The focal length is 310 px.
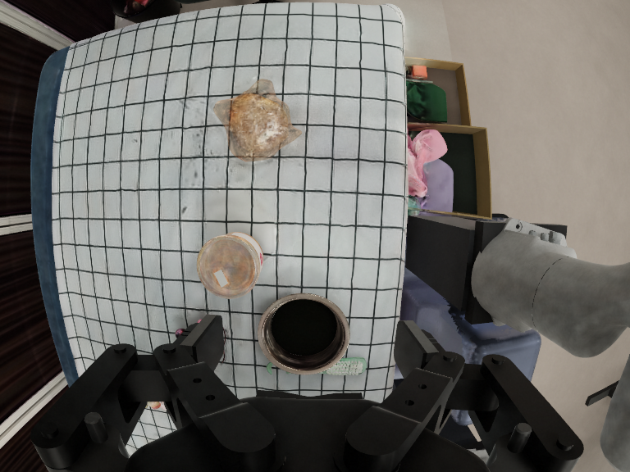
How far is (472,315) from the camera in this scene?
45.0 centimetres

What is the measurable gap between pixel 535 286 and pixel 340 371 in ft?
1.043

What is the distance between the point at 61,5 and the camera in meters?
0.518

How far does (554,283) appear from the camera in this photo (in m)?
0.278

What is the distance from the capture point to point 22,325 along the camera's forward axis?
0.557 meters

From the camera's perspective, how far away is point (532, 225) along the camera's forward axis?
1.400 feet

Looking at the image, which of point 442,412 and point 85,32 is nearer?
point 442,412

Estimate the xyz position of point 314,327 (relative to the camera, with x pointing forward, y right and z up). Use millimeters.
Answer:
(459, -1, -141)

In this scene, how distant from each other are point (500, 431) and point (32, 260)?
3.409 feet

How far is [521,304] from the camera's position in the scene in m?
0.331

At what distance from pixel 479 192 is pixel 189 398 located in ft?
3.250

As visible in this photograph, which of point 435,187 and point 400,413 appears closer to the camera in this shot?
point 400,413

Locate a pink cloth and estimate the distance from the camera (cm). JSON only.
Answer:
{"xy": [429, 140], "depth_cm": 79.0}

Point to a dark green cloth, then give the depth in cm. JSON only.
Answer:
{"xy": [417, 97], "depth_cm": 82.2}

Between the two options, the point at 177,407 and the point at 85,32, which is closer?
the point at 177,407

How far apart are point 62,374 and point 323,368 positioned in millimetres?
890

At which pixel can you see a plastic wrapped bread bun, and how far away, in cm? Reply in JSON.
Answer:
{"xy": [268, 125], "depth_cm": 39.2}

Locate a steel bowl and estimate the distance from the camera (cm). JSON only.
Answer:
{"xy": [314, 319], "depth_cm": 45.7}

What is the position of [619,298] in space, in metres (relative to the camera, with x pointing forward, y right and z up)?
(0.175, 0.275, -0.057)

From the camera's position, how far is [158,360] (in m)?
0.088

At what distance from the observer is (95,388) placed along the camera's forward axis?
0.065m
